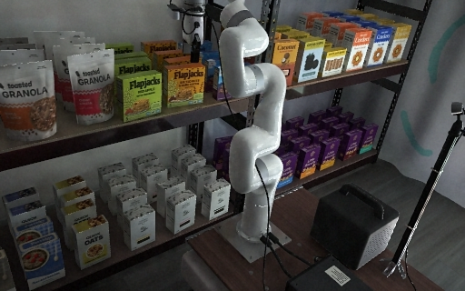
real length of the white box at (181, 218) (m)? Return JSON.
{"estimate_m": 0.19}
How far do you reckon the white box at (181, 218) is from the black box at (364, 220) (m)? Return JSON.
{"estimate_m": 0.86}
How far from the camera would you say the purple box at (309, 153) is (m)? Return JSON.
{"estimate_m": 2.24}
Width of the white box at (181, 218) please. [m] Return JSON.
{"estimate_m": 0.14}
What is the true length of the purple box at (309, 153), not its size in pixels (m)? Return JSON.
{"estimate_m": 0.21}
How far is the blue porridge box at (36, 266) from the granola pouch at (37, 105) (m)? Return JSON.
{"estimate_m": 0.66}
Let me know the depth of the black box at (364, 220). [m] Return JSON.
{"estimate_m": 1.28}
